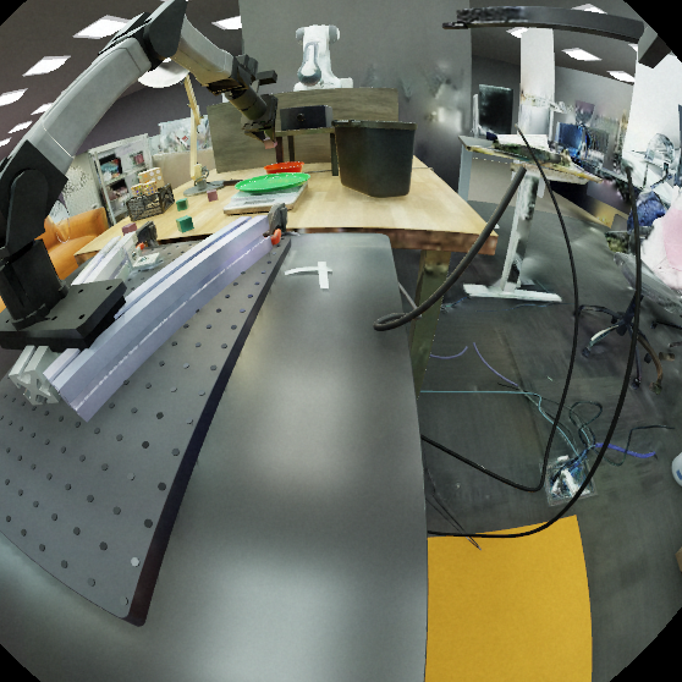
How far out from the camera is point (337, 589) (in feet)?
0.397

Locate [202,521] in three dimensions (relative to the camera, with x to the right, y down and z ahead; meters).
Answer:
(-0.079, 0.106, 0.146)

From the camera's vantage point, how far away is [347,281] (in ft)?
1.121

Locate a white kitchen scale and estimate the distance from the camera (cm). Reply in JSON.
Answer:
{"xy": [263, 202], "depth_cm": 55.5}

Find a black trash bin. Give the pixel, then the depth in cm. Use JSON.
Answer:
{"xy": [386, 171], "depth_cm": 54.1}

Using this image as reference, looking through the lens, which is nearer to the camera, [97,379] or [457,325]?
[97,379]

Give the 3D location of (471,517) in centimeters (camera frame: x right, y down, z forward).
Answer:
(38.8, 51.8, 75.4)

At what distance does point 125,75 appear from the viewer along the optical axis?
189 millimetres

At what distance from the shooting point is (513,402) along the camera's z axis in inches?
41.68

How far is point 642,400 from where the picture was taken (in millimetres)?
972

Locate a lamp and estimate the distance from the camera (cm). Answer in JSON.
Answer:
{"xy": [169, 75], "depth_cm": 47.9}

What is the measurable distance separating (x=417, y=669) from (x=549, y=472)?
104.1 cm

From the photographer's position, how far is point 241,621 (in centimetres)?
10.4

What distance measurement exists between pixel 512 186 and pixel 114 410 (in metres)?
0.322

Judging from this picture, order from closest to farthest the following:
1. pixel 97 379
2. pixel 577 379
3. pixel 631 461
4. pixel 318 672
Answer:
1. pixel 318 672
2. pixel 97 379
3. pixel 631 461
4. pixel 577 379

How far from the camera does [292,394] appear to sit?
0.222 metres

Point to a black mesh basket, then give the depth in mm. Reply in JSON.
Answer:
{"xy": [146, 210], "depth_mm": 626}

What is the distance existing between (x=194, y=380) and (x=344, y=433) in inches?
4.60

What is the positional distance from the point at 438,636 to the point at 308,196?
44.26 inches

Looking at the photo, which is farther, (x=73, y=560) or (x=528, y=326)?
(x=528, y=326)

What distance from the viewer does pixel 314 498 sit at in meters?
0.162
